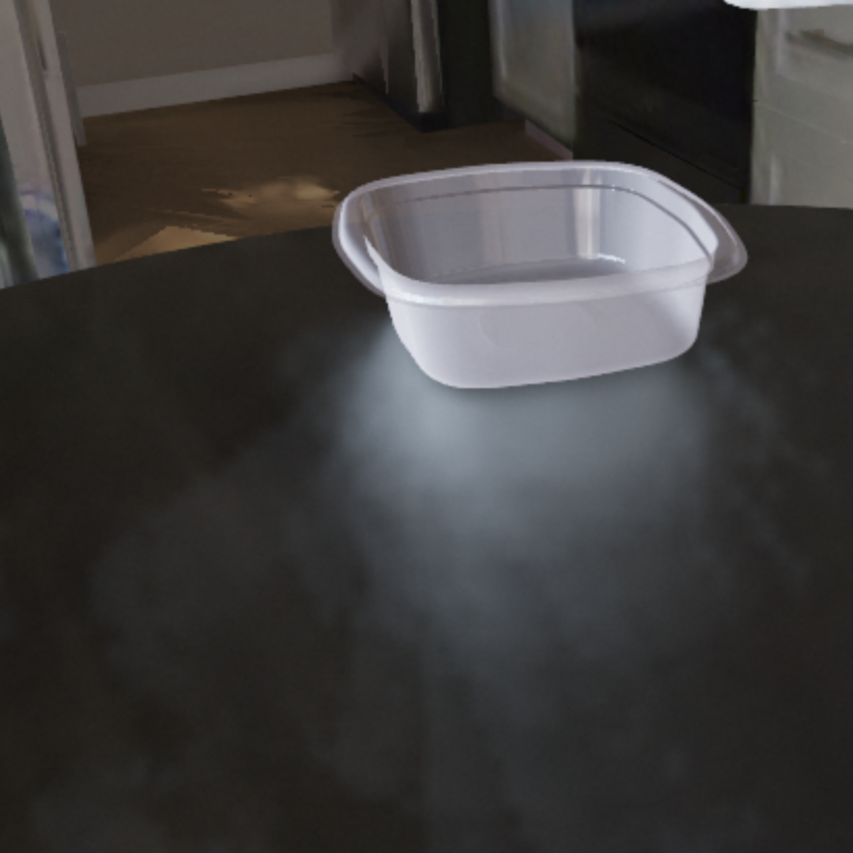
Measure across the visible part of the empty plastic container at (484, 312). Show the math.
True size ~ 16.3 cm
Edges: (369, 289), (744, 248)
Apparent size = sqrt((744 - 369)**2 + (289 - 248)**2) = 377 px
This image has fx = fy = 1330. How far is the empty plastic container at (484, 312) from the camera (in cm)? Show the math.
Depth = focal length * true size / apparent size = 1330 * 16.3 / 377 = 57.5 cm
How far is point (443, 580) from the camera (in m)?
0.46
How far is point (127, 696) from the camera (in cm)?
41.4
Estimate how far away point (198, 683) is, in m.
0.42
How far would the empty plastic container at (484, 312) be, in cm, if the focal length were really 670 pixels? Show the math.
Depth = focal length * true size / apparent size = 670 * 16.3 / 377 = 29.0 cm
